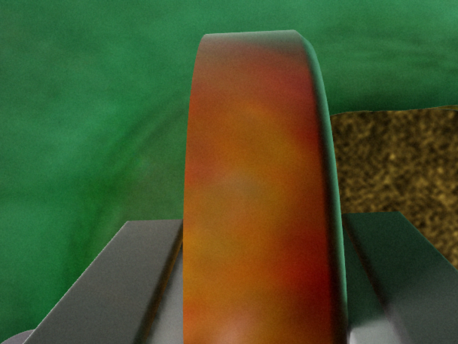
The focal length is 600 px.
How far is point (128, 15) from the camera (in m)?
0.175
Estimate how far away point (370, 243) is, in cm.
5.5
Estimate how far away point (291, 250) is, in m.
0.041
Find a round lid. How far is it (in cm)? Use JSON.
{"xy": [271, 146], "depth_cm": 4.4}
